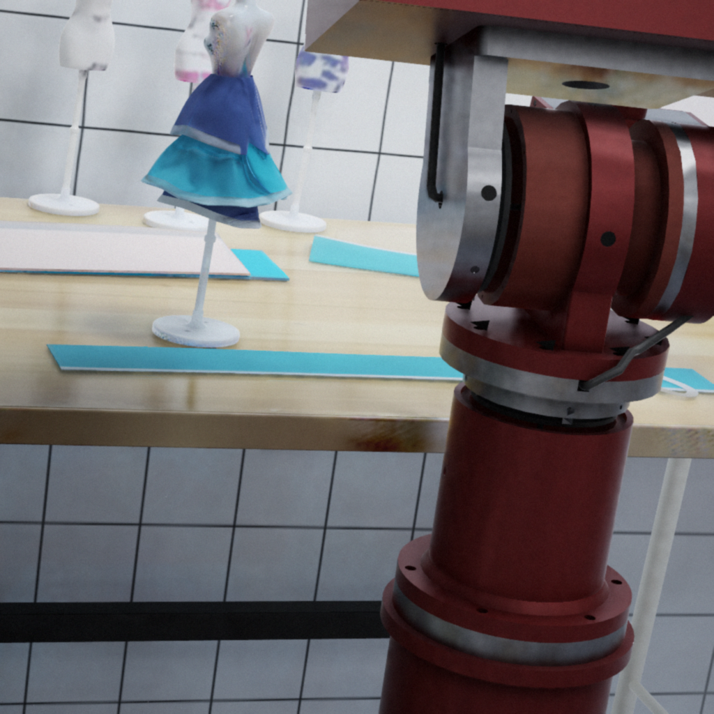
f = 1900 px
**What's the depth of the point at (528, 155) in this frame? [m]**
around 0.97 meters

**What's the depth of the long turquoise strip near (93, 360) in this frame? [m]**
around 1.29 meters

**What's the depth of the pale pink paper strip near (74, 253) in this frame? [m]**
around 1.54 meters

**What's the depth of the white dress form near (79, 47) in this frame? [m]**
around 1.67 meters

**What's the depth of the point at (481, 677) in this frame? [m]**
around 1.02 meters

